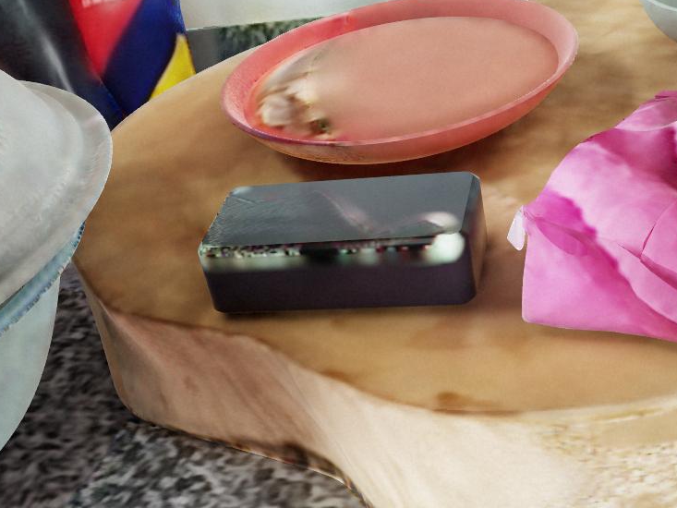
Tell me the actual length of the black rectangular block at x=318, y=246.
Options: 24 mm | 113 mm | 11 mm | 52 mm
113 mm
